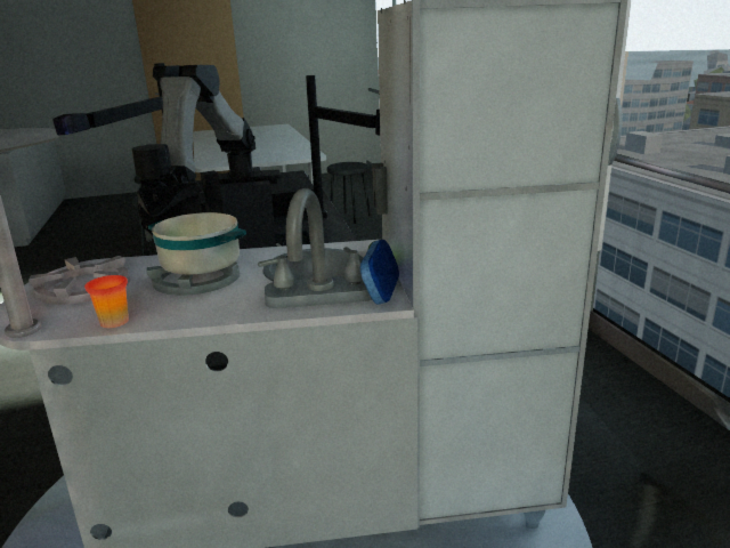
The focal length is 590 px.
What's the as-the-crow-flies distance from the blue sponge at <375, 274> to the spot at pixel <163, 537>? 510 mm
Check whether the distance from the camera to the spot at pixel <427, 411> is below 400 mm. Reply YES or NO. NO
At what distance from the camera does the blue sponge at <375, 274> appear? 782 mm
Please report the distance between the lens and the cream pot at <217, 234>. 848 mm
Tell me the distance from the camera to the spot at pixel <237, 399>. 808 mm
